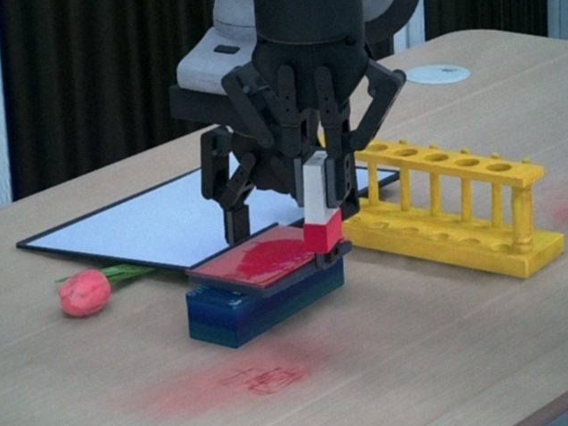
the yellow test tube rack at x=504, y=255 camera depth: 1.84 meters
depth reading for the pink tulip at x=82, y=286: 1.79 meters
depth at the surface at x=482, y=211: 2.00 meters
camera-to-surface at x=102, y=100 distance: 2.59 meters
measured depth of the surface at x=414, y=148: 1.90 meters
